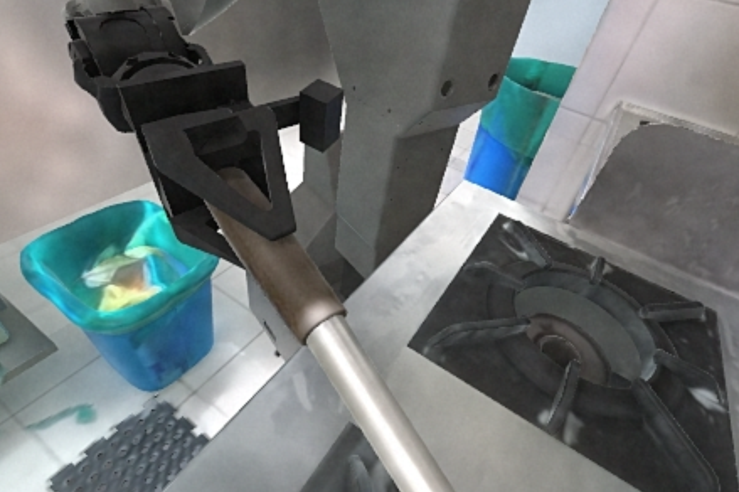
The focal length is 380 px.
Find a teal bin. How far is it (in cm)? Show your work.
Location: (118, 245)
Opposite edges: (74, 220), (206, 353)
Apparent size = √((206 − 74)² + (353 − 220)²) = 187 px
Actual size ≈ 49.5 cm
Depth = focal length × actual size ÷ apparent size = 380 × 49.5 ÷ 187 = 100.6 cm
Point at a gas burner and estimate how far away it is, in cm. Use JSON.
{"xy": [692, 433], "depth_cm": 36.4}
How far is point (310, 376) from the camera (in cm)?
34.8
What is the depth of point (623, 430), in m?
0.356
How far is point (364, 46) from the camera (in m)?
0.665
